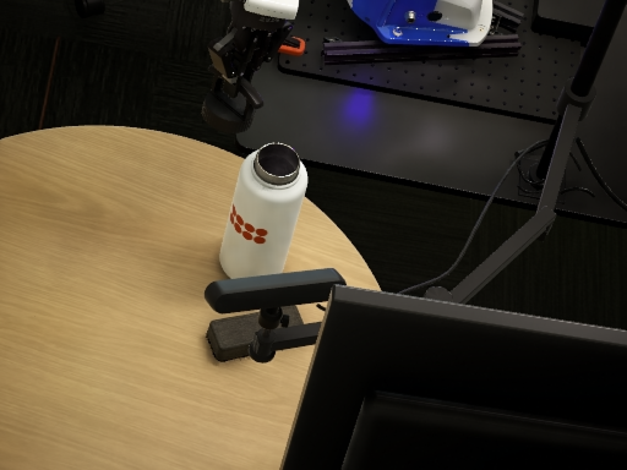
distance from camera to the white bottle at (x=271, y=230) - 9.6 ft
estimated 3D distance, the black lid at (x=221, y=110) to point (x=341, y=197) - 3.9 ft
point (x=371, y=403) compared to point (x=236, y=145), nearer - point (x=371, y=403)
depth at the black lid at (x=221, y=110) - 9.4 ft
